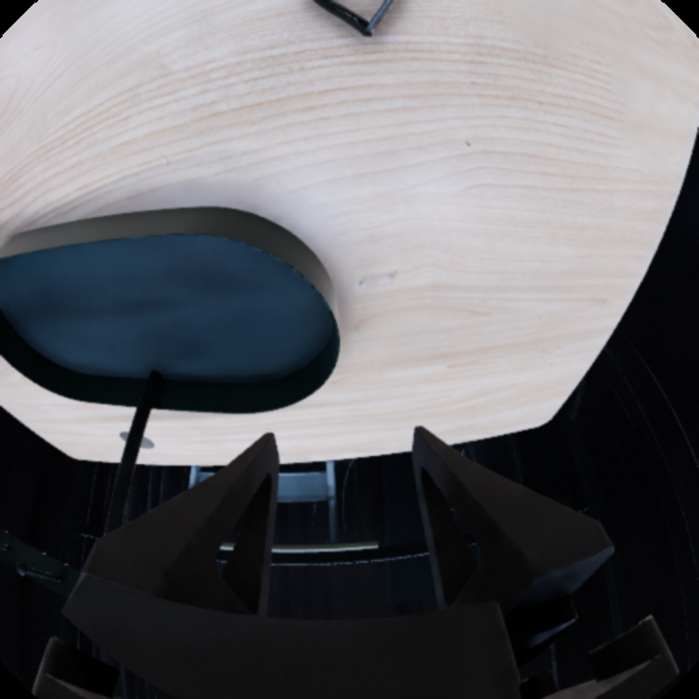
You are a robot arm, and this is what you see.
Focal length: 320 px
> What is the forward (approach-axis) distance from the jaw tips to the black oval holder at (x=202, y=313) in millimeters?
99 millimetres.
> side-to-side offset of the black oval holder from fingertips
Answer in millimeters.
90 millimetres left.
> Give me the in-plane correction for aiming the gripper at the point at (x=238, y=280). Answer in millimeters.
60 millimetres left and 40 millimetres up.
